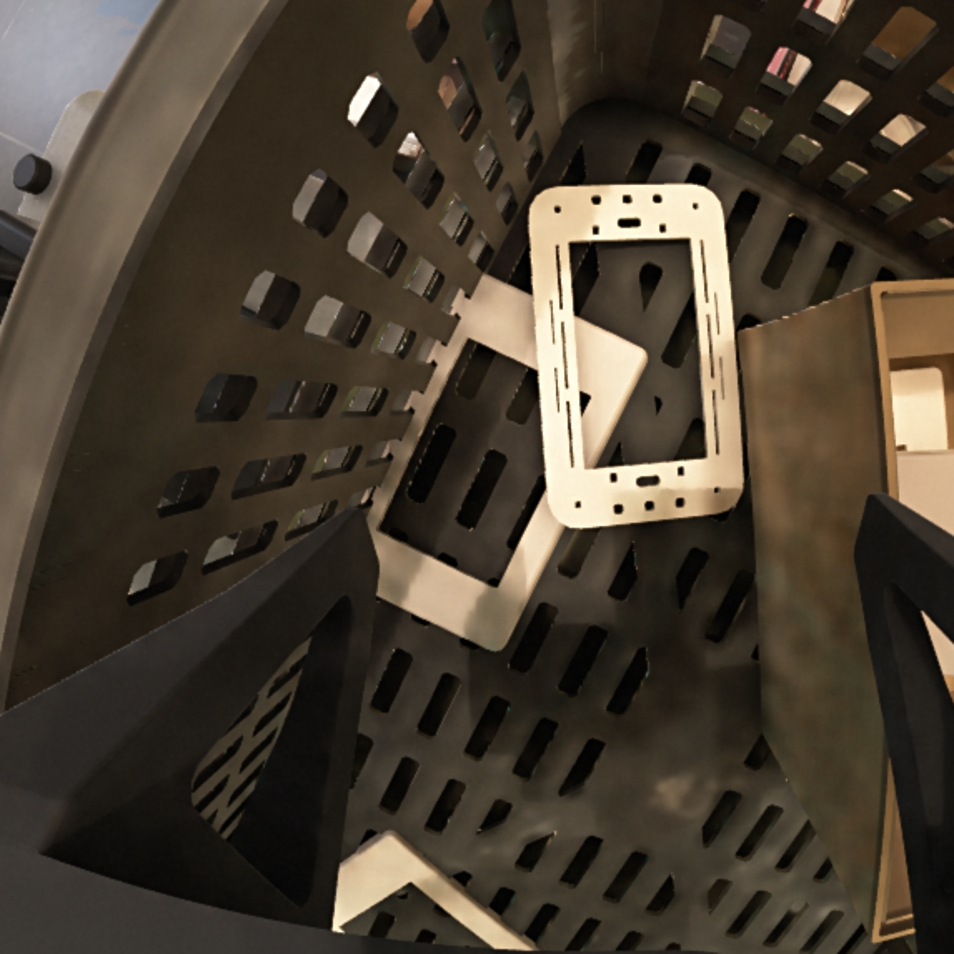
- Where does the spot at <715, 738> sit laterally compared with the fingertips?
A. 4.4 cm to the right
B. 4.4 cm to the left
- A.
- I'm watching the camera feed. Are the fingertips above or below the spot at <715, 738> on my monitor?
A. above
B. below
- A.
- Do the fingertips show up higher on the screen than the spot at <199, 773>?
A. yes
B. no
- A.
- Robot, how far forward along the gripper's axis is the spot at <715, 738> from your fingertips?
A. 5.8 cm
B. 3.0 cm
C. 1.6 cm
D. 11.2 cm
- A.
